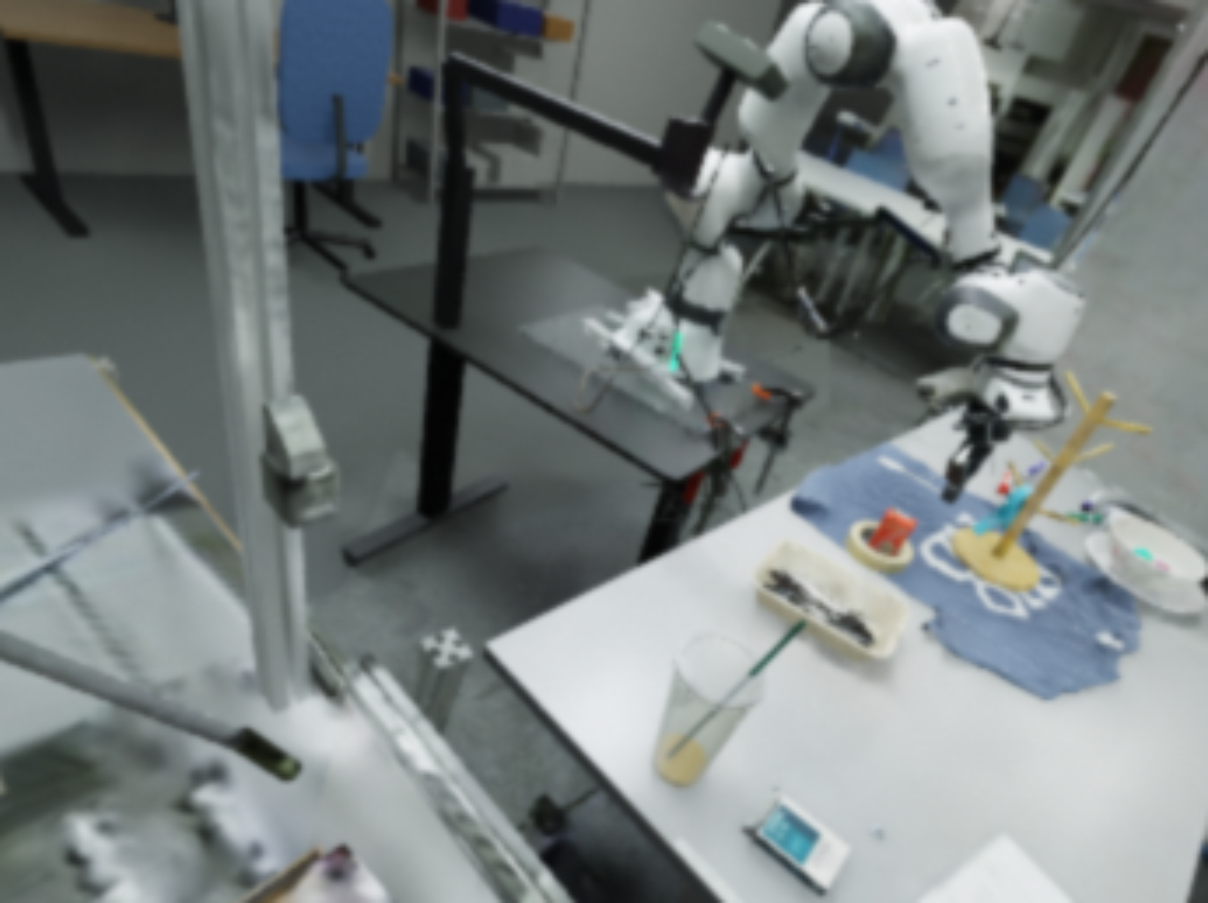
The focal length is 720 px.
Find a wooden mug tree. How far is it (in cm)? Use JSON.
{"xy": [996, 561], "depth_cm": 130.0}
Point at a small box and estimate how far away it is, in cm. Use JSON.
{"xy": [803, 862], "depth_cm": 73.4}
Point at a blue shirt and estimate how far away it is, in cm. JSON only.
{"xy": [1020, 631], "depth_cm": 117.5}
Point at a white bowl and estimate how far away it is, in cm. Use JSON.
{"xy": [1174, 551], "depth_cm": 142.3}
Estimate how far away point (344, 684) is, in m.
0.757
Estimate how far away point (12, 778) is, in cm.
63.8
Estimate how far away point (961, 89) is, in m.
0.896
